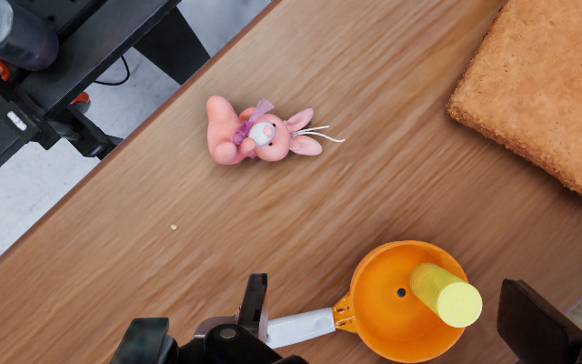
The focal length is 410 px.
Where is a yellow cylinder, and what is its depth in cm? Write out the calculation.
Pixel: (447, 299)
Opposite edges: (431, 309), (459, 278)
Size in pixels = sqrt((459 - 431)**2 + (309 - 278)**2) = 42 px
True size ~ 2.8 cm
Depth = focal length * true size / size in pixels = 410 * 2.8 / 42 = 27.3 cm
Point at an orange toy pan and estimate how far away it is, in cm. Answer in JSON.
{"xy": [379, 281], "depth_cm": 32.4}
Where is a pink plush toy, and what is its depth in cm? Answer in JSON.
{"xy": [248, 136], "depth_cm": 29.5}
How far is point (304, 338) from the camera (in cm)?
28.9
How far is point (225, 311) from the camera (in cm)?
32.8
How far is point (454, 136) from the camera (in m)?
0.328
